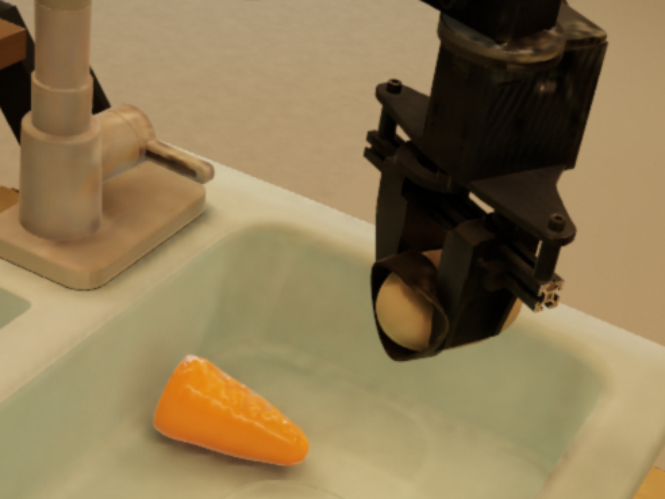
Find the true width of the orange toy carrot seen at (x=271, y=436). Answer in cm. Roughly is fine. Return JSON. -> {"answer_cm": 3}
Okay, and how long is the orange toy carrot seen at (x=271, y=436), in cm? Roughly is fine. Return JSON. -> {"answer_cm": 6}
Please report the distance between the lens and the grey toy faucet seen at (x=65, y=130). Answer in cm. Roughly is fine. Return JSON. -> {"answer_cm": 53}
